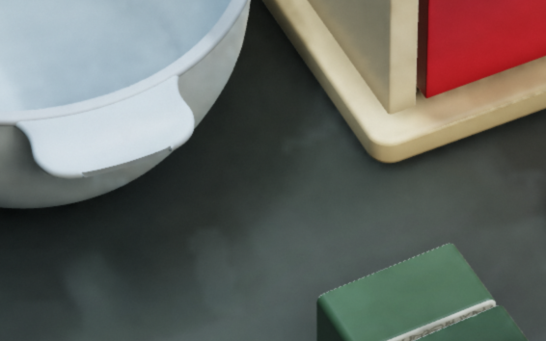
Say the depth of the surface at [292, 334].
Approximately 74.0 centimeters
How far is the surface at [174, 266] from me, looking through this camera?
Approximately 75.6 centimeters
So how far away from us is the surface at [226, 219] in this picture?
Approximately 76.6 centimeters
Give the depth of the surface at [182, 198] relative to the camera.
Approximately 77.1 centimeters
How far from the surface at [368, 143] is the surface at [182, 198]?
Approximately 5.0 centimeters
Need depth of the surface at [333, 4] from the camera.
Approximately 78.9 centimeters
